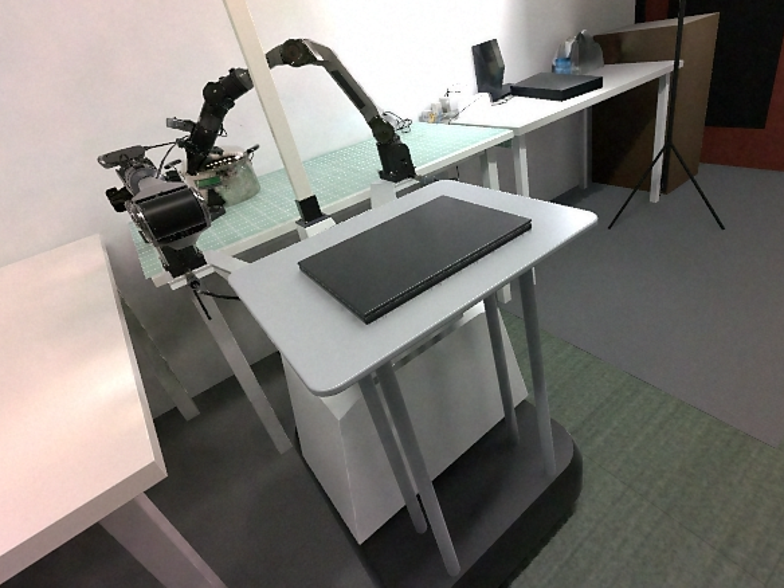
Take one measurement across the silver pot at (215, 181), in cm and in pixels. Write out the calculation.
True span ≈ 11.8 cm
Edges: (227, 165), (245, 200)
Span in the image = √((245 − 227)² + (200 − 165)²) = 39 px
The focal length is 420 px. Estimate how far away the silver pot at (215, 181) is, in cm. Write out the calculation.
Depth = focal length × true span ÷ span in the image = 420 × 11.8 ÷ 39 = 127.1 cm
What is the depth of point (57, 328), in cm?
83.6
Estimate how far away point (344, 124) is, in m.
1.76
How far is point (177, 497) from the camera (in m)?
1.32
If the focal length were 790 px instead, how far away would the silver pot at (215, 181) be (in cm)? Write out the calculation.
Depth = focal length × true span ÷ span in the image = 790 × 11.8 ÷ 39 = 239.0 cm
